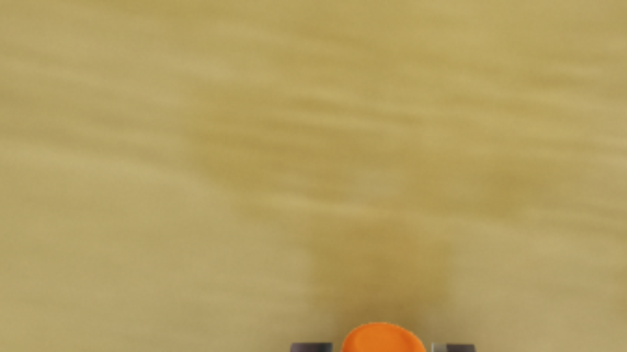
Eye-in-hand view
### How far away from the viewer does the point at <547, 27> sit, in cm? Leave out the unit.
10.5

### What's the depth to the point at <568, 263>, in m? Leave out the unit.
0.127

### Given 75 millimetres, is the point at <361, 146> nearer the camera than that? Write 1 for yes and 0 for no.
0

